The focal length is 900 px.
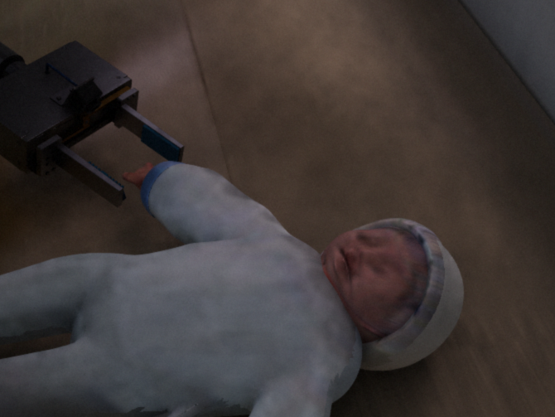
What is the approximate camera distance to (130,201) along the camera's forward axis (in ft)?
2.99

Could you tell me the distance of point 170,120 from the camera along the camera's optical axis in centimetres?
102.8

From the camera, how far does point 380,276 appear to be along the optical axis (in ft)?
2.24

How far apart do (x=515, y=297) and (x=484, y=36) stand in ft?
1.63

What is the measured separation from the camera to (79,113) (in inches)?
34.47

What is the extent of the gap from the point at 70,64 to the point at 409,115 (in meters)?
0.39

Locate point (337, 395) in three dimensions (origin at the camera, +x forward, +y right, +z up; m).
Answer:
(0.673, 0.045, -0.140)

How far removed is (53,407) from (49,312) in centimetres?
9.0

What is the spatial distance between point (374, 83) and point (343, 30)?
0.14m

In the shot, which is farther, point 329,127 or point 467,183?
point 329,127

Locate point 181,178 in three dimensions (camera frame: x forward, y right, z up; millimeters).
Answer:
(797, -85, 26)

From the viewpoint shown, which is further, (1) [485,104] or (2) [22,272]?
(1) [485,104]

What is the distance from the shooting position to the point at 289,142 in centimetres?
100.7

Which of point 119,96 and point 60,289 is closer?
point 60,289

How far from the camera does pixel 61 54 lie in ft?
3.02

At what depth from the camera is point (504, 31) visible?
116.6 cm

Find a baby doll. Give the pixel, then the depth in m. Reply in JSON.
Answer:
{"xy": [271, 296], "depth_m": 0.669}

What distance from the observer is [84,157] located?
0.97 m
